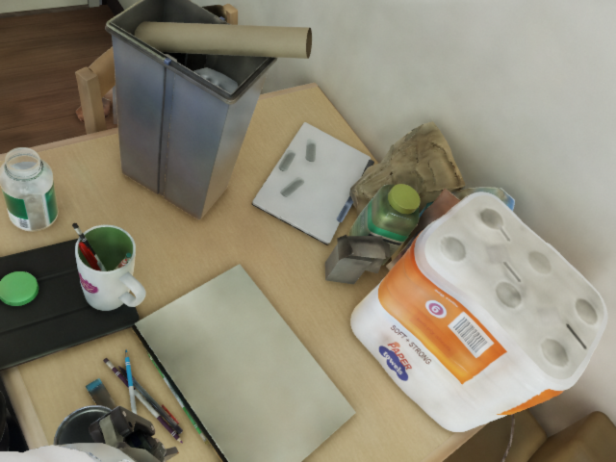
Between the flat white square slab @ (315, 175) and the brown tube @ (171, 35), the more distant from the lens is the flat white square slab.
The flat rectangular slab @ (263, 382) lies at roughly 0.89 m from the camera.
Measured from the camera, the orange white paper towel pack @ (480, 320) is 0.78 m away.
